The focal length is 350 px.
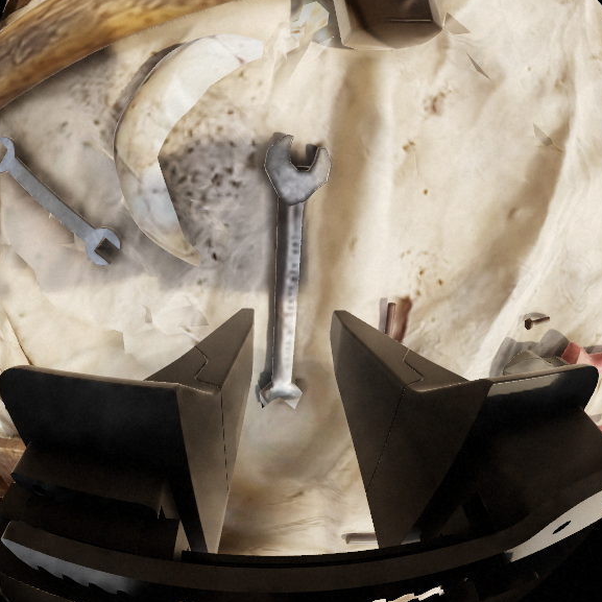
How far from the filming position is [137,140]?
102mm

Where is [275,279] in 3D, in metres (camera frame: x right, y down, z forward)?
(-0.011, -0.009, 0.149)

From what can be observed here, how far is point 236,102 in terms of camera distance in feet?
0.406

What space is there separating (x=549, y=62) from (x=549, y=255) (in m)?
0.103

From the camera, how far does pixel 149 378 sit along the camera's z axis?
0.061 metres

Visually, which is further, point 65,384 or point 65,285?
point 65,285

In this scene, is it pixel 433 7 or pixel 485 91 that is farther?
pixel 485 91

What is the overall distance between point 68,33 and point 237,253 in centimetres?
11.5

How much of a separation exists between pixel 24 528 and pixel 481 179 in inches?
7.47

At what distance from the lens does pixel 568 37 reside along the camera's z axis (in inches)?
4.63

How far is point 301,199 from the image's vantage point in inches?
5.40

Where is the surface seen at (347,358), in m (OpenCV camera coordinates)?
(0.013, 0.016, 0.096)

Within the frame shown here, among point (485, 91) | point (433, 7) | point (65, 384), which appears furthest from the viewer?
point (485, 91)

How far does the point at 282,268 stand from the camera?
146 mm

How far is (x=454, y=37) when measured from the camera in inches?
4.60

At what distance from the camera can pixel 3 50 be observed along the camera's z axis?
77 mm

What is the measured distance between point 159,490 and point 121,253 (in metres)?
0.125
